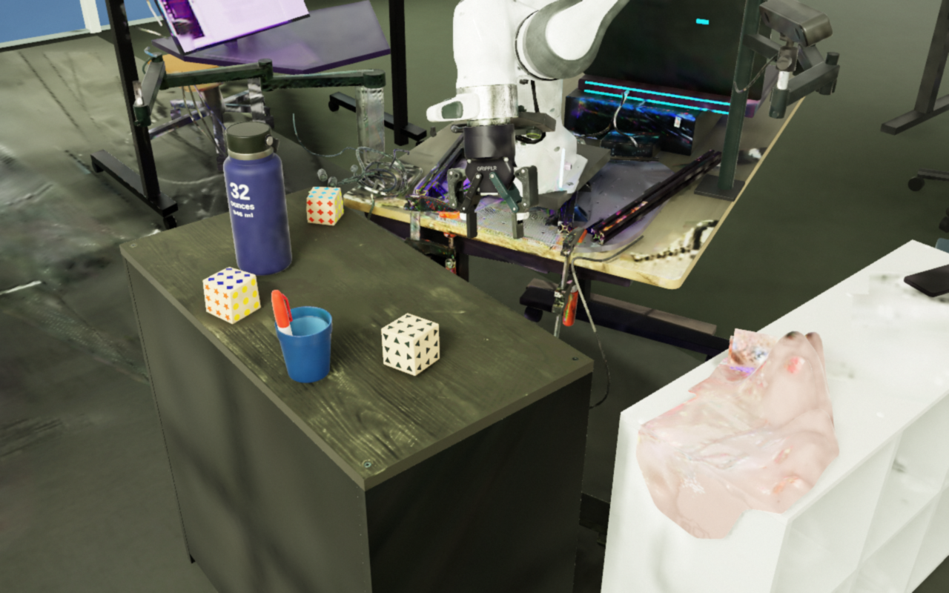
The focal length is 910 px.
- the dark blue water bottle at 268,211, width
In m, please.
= 0.09
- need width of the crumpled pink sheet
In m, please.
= 0.34
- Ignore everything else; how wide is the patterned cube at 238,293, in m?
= 0.08
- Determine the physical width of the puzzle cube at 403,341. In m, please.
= 0.08
